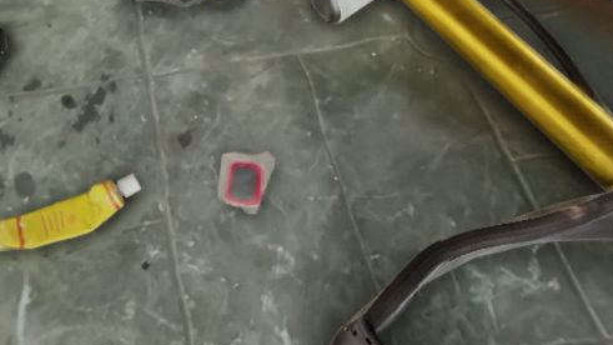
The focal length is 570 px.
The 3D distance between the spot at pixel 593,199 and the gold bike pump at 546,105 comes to 10 centimetres.
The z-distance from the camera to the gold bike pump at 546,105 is 40 centimetres.
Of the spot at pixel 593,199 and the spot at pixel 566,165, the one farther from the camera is the spot at pixel 566,165.
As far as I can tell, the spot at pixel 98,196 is 35 centimetres from the camera.
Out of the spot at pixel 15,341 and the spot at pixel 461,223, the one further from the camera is the spot at pixel 461,223.
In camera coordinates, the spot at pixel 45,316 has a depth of 32 centimetres.
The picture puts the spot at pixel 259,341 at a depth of 34 centimetres.
